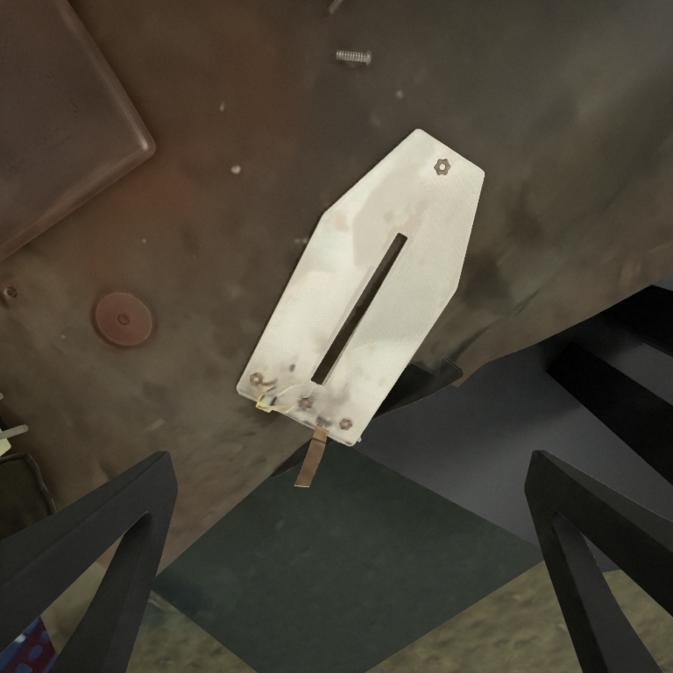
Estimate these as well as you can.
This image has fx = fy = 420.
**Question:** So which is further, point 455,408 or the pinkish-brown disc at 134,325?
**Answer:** point 455,408

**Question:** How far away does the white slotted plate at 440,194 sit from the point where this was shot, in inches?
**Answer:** 8.2

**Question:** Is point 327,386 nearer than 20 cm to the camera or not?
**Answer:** No

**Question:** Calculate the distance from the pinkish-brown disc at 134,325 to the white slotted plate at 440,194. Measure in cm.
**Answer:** 17.4

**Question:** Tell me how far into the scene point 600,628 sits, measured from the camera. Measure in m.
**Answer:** 0.084

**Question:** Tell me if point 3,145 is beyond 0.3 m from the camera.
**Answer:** No

